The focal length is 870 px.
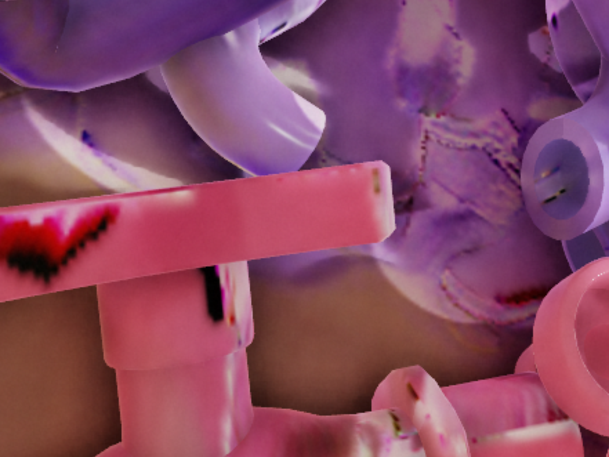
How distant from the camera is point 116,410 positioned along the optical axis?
130mm

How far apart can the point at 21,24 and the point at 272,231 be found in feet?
0.15

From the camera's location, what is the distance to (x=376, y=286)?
0.466 feet

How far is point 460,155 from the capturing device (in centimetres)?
15.1

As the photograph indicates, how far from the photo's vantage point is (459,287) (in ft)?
0.47

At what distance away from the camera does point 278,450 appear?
109 millimetres

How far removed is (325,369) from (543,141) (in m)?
0.05

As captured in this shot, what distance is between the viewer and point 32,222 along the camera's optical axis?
9.0 cm

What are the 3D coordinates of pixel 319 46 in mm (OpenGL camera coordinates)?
(3, 32, -153)

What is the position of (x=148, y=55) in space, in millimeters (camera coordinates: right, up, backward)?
(-21, 24, -123)

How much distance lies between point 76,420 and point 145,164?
4.0 cm

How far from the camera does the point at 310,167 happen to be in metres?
0.15

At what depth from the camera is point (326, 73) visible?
0.15 metres

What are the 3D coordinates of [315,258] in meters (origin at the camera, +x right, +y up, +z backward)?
(0.002, -0.005, -0.142)

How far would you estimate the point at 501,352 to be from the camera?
0.14m
